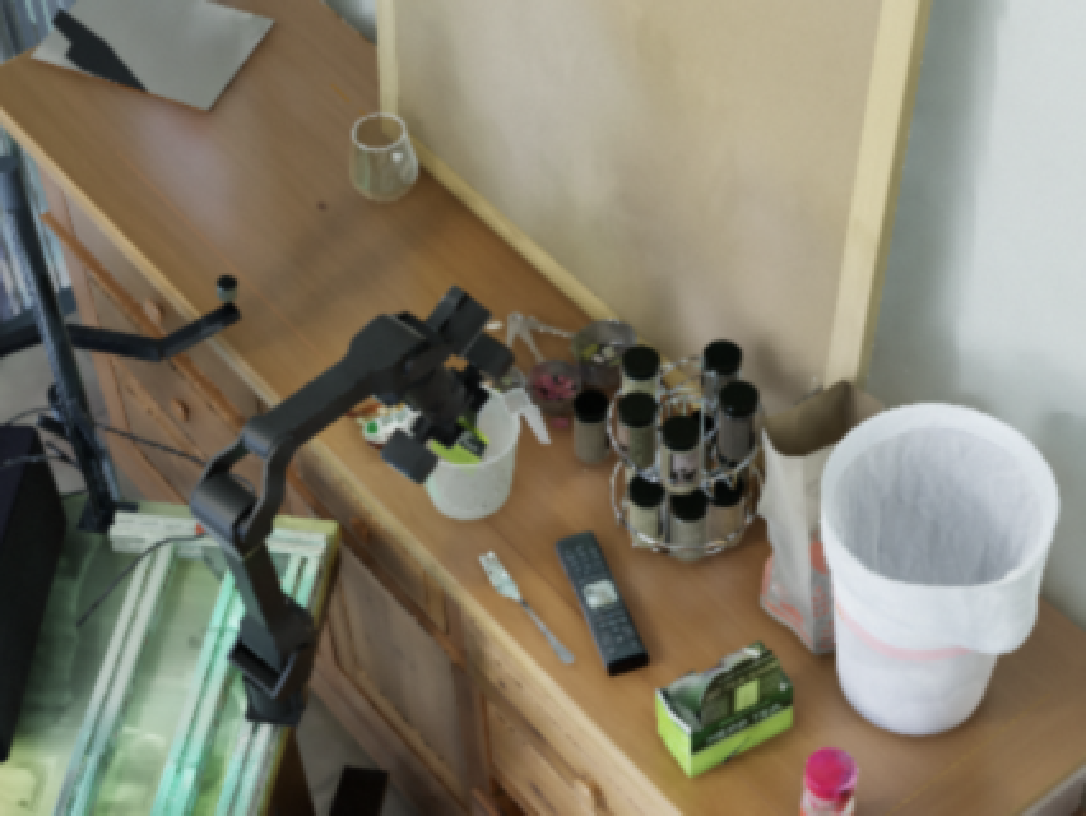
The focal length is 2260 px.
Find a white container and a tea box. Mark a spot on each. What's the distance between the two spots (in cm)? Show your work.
White container: pixel (962, 531), depth: about 244.1 cm
Tea box: pixel (738, 677), depth: about 236.1 cm
Offset in the image plane: about 29.3 cm
Depth offset = 244.1 - 236.1 = 8.0 cm
Distance = sqrt(offset in the image plane^2 + depth offset^2) = sqrt(29.3^2 + 8.0^2) = 30.4 cm
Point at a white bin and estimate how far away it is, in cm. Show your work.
Location: (911, 702)
Edge pixels: (836, 641), (975, 707)
Span in the image = sqrt((975 - 836)^2 + (707 - 641)^2) = 154 px
True span: about 17.6 cm
Distance from the camera = focal length * true span / span in the image = 2260 * 17.6 / 154 = 258.3 cm
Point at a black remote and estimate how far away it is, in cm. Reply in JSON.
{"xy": [587, 577], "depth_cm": 261.0}
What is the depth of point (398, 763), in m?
3.434
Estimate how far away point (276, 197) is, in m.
3.100
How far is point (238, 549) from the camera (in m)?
2.339
